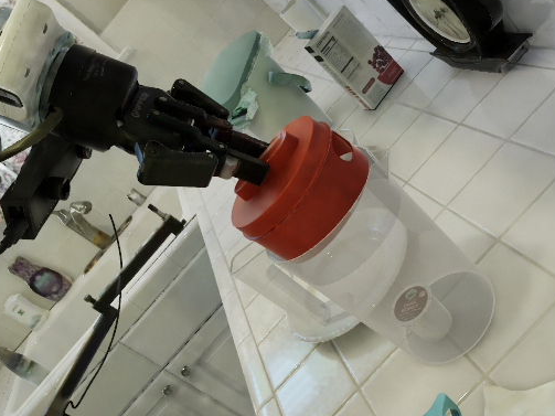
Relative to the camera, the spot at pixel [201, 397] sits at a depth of 63 inches.
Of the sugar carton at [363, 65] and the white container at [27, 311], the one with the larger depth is the white container.
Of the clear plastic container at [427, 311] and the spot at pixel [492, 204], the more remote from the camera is the spot at pixel [492, 204].
